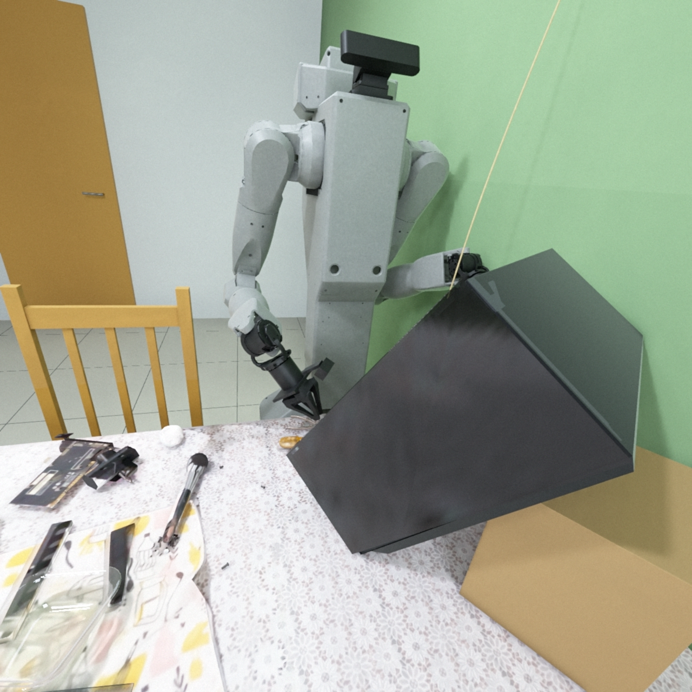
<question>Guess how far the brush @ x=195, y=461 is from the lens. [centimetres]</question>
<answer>66.0</answer>
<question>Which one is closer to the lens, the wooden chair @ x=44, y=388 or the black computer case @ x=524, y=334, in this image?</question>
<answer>black computer case</answer>
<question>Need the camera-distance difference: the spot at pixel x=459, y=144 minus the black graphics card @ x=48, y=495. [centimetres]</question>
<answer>41.5</answer>
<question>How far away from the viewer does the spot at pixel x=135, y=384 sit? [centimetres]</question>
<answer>219.0</answer>
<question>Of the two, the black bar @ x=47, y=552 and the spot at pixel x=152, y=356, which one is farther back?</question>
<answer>spot at pixel x=152, y=356</answer>
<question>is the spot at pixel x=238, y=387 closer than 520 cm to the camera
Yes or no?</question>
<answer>yes</answer>
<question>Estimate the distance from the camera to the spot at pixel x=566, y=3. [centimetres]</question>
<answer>66.2</answer>
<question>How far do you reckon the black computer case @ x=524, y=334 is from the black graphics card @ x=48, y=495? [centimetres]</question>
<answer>75.3</answer>
